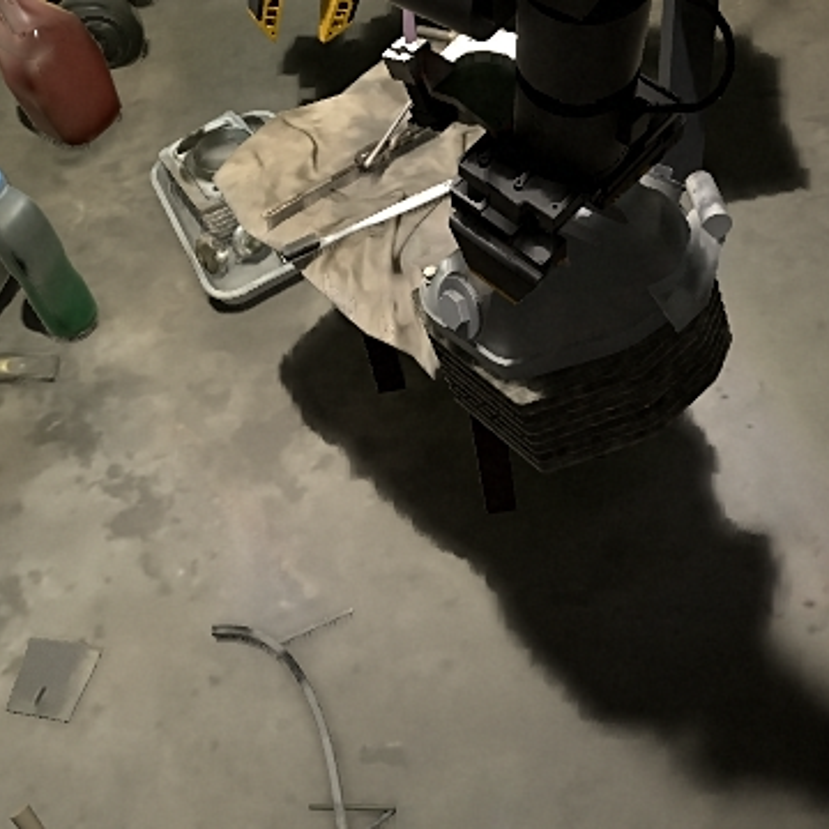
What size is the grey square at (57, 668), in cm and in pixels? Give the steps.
True size ≈ 7.6 cm
Edge pixels: (41, 717), (67, 640)
Size in the image = √((67 − 41)² + (717 − 640)²) = 81 px
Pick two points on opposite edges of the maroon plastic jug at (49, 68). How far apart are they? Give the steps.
True size ≈ 12.8 cm
Edge pixels: (7, 85), (101, 48)
Size in the image = √((101 − 7)² + (85 − 48)²) = 101 px
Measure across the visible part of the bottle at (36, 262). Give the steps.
True size ≈ 6.2 cm
Edge pixels: (13, 277), (64, 246)
Size in the image = √((64 − 13)² + (277 − 246)²) = 60 px
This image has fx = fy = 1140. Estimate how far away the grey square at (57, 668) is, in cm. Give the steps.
Distance = focal length × true size ÷ size in the image = 1140 × 7.6 ÷ 81 = 107.0 cm
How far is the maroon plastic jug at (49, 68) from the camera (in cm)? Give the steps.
Distance = focal length × true size ÷ size in the image = 1140 × 12.8 ÷ 101 = 144.5 cm
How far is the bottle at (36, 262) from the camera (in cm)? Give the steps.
Distance = focal length × true size ÷ size in the image = 1140 × 6.2 ÷ 60 = 117.8 cm
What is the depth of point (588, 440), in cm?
70.0
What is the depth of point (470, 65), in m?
0.59
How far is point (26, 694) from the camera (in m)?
1.08
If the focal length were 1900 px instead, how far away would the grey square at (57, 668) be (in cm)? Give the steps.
Distance = focal length × true size ÷ size in the image = 1900 × 7.6 ÷ 81 = 178.3 cm
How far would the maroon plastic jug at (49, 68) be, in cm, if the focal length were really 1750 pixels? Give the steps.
Distance = focal length × true size ÷ size in the image = 1750 × 12.8 ÷ 101 = 221.8 cm
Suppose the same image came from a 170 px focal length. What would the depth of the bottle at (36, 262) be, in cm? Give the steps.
Distance = focal length × true size ÷ size in the image = 170 × 6.2 ÷ 60 = 17.6 cm
